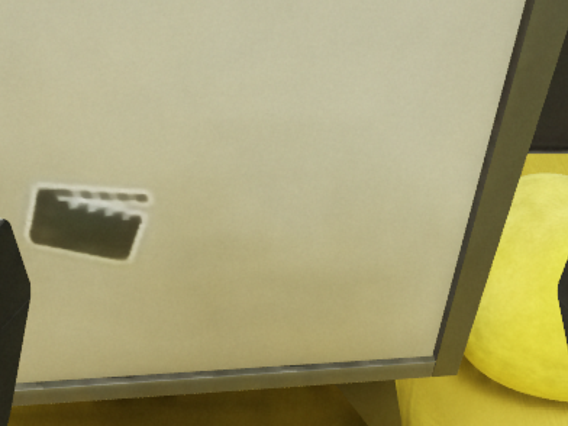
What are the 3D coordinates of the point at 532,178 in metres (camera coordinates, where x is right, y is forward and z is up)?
(0.191, 0.538, 0.026)

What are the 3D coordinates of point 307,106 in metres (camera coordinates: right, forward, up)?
(0.009, 0.263, 0.040)

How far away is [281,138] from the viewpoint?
272 millimetres

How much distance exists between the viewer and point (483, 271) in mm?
336

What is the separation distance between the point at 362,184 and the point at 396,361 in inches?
5.46

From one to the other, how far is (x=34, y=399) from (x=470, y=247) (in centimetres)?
24.9

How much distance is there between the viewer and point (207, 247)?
313mm

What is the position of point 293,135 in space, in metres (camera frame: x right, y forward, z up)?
(0.004, 0.272, 0.030)

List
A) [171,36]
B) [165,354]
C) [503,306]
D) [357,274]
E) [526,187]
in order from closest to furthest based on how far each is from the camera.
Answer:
[171,36], [357,274], [165,354], [503,306], [526,187]

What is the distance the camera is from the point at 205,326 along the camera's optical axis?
0.354 m

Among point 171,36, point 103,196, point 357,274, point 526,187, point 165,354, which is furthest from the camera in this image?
point 526,187

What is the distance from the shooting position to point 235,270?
32.5 cm

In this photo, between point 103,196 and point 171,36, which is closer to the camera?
point 171,36

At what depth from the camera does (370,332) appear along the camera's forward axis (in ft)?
1.210

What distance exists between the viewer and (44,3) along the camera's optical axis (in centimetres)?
22.6

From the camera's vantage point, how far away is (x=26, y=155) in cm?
26.9

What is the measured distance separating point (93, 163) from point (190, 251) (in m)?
0.064

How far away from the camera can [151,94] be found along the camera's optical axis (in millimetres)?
254

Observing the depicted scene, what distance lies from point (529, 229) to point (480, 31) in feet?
0.913

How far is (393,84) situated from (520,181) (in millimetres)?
316

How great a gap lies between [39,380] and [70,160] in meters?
0.161

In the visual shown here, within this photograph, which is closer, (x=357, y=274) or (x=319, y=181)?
(x=319, y=181)

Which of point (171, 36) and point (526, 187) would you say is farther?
point (526, 187)
